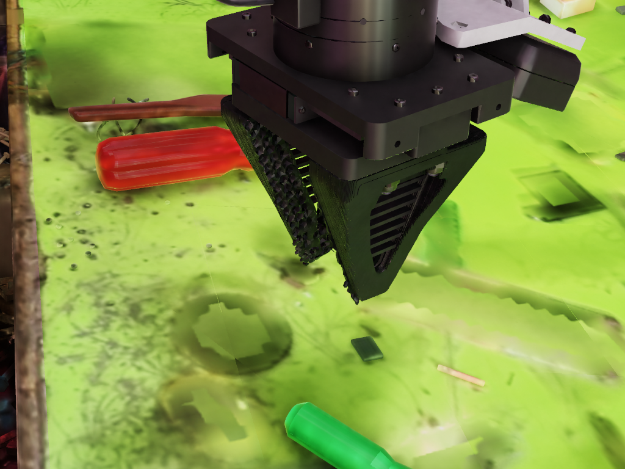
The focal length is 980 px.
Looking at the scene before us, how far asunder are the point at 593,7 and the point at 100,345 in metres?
0.59

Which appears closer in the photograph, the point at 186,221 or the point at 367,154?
the point at 367,154

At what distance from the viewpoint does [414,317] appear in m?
0.52

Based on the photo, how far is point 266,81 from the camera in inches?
13.40

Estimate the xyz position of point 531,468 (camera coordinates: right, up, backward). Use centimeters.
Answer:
(10.0, -10.7, -44.7)

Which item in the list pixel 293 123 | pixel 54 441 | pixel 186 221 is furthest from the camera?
pixel 186 221

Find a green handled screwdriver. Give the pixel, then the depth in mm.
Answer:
(337,442), 423 mm

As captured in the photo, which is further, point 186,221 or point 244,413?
point 186,221

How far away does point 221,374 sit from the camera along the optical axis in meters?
0.47

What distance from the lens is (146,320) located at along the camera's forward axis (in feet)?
1.64

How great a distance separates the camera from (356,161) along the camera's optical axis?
12.48 inches

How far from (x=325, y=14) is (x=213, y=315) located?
0.23m

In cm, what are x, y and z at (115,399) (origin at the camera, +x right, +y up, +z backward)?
(-9.1, -7.7, -45.5)

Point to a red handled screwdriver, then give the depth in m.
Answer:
[179,162], 0.581 m

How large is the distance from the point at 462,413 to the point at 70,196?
0.26m

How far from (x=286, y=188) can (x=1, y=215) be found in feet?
1.48

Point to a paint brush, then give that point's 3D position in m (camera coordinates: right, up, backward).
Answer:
[110,113], at (-0.128, 0.077, -0.623)

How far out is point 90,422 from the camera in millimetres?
442

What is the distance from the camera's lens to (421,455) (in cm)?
44.7

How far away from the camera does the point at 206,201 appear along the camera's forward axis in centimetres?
58.8
